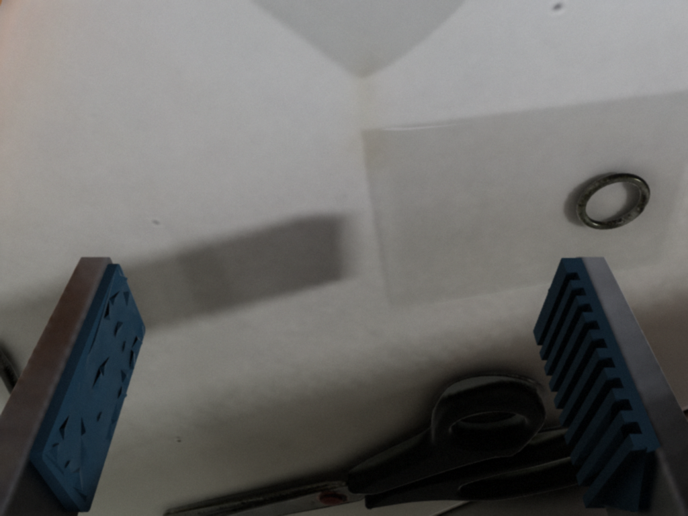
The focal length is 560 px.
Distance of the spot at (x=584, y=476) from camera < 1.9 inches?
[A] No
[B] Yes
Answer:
A
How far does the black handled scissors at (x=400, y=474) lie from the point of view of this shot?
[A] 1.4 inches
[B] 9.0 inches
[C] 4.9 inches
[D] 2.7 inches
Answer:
B
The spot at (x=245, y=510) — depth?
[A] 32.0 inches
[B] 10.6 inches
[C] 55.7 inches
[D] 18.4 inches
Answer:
B
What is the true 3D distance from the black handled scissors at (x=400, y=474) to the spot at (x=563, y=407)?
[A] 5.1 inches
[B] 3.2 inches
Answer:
A
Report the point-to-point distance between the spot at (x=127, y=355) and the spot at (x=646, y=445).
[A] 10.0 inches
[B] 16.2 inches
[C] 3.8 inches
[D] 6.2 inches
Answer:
C
